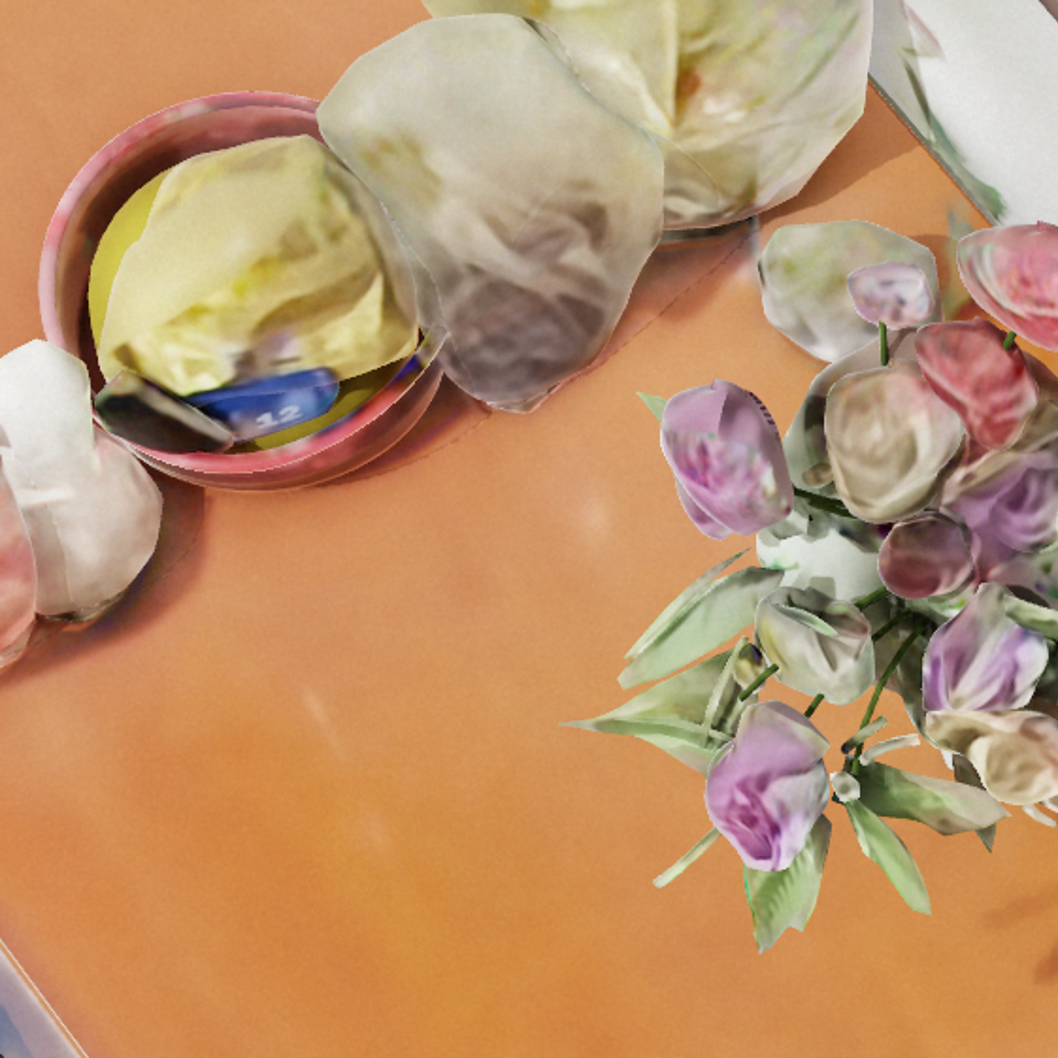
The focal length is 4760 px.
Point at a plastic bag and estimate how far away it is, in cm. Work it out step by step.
Position in the image: (413, 112)
Endpoints: (403, 253), (644, 130)
Apparent size = sqrt((644 - 403)^2 + (253 - 130)^2) = 271 px
Real size ≈ 12.4 cm
Distance = focal length * real size / apparent size = 4760 * 12.4 / 271 = 217.8 cm
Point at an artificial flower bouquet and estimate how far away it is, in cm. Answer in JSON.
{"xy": [1011, 485], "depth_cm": 184.6}
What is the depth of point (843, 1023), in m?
2.121
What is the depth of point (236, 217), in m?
2.082
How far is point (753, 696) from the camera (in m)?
1.892
